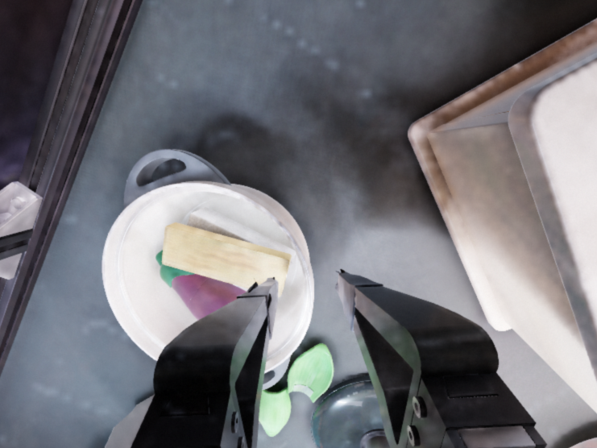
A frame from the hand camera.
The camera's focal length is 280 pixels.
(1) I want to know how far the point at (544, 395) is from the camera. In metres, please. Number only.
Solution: 0.204
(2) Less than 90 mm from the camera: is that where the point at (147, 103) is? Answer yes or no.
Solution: no
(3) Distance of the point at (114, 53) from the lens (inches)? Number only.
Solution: 6.7
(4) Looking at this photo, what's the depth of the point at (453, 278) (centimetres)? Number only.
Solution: 18.9
